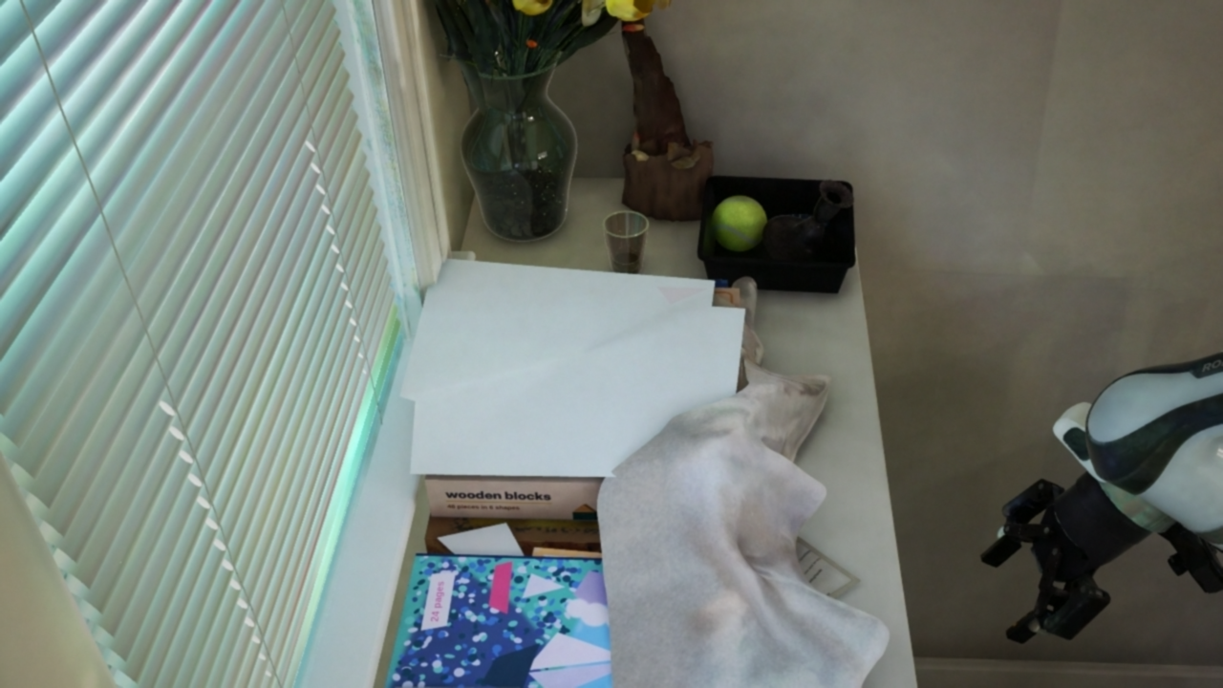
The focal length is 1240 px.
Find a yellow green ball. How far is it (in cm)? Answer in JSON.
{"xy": [732, 230], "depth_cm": 141.0}
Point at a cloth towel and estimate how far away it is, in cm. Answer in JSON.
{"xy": [679, 595], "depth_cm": 96.7}
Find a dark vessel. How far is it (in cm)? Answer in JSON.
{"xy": [810, 245], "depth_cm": 139.4}
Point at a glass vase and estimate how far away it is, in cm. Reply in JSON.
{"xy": [528, 149], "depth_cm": 138.6}
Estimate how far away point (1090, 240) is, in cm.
160.2
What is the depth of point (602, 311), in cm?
119.4
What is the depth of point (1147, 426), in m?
0.927
